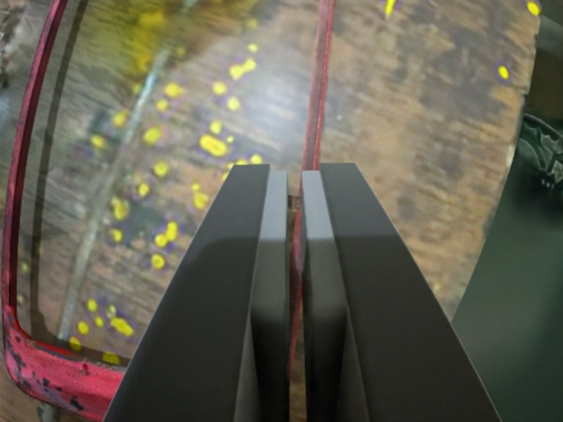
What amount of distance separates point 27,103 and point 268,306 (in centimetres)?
8.4

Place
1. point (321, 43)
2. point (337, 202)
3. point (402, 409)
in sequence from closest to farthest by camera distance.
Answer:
point (402, 409) < point (337, 202) < point (321, 43)

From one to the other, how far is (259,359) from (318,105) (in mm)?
54

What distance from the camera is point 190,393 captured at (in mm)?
22

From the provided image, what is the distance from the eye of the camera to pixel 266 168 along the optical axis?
0.062 meters

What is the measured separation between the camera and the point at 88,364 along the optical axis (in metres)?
0.074

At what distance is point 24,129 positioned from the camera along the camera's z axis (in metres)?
0.075

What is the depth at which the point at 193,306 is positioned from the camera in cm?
3.0

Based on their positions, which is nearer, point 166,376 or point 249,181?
point 166,376

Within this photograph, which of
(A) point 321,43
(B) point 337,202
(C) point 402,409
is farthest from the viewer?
(A) point 321,43

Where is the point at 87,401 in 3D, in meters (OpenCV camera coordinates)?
(-0.047, 0.047, 0.074)

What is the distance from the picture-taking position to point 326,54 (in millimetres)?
73

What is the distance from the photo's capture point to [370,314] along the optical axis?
0.029 metres

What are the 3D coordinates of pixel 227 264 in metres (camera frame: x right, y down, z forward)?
(-0.005, 0.005, 0.036)

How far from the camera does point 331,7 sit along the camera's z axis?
0.240ft

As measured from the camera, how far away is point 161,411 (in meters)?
0.021

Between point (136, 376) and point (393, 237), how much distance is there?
30mm

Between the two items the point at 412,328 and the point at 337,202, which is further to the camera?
the point at 337,202

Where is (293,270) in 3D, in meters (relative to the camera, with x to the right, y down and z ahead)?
(0.002, 0.012, 0.073)

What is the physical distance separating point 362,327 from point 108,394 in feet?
0.245
